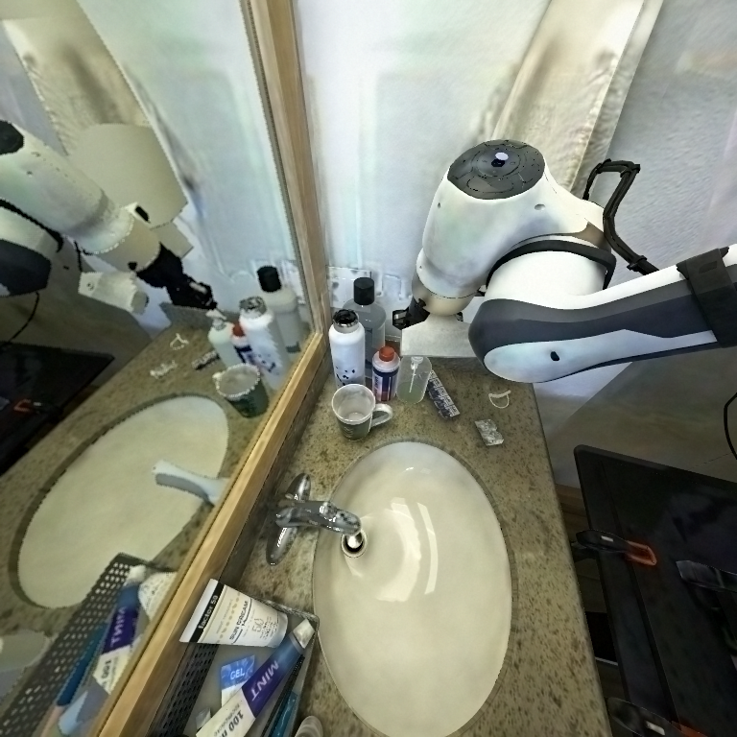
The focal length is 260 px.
> depth from camera for the white tall bottle at (352,331)
I need it in mm. Digits only.
497
> which is deeper the point at (335,525) or the point at (476,202)
point at (335,525)
> What's the depth to the point at (125,653)? I need it in mm. Digits only.
265
> Depth reading at the white tube at (213,620)? I need it in mm. Digits only.
339
